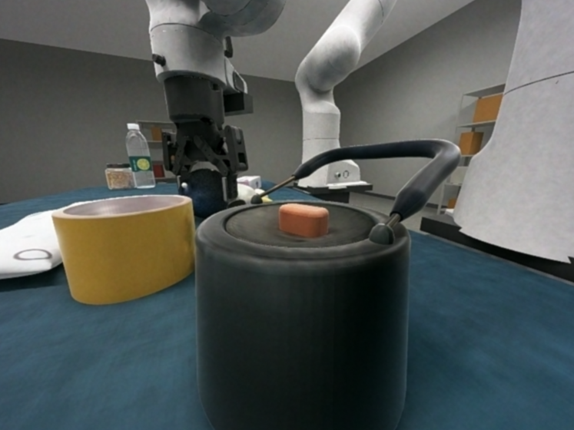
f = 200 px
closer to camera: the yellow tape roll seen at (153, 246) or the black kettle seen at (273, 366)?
I'd say the black kettle.
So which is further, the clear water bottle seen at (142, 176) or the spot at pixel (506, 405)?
I think the clear water bottle seen at (142, 176).
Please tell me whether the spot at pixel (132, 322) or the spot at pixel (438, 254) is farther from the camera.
The spot at pixel (438, 254) sits farther back.
